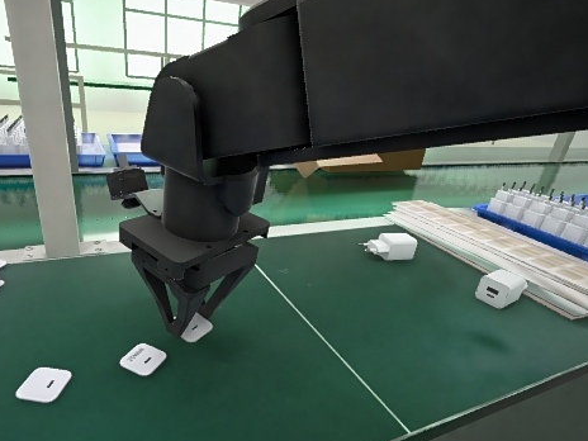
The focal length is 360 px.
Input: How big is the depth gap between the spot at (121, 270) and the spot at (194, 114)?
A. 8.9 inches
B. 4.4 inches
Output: A
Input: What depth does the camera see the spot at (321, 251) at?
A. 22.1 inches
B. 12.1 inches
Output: A
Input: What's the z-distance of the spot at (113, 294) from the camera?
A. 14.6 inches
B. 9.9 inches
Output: A
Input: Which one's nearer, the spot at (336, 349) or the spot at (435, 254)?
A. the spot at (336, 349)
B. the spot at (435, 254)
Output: A
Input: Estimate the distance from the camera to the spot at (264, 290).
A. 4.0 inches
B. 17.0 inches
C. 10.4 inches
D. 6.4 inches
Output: B
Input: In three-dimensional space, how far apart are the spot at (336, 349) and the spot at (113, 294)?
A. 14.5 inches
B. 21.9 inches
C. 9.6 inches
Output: C
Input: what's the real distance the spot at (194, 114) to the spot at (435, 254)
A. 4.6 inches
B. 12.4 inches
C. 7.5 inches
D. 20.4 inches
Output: D
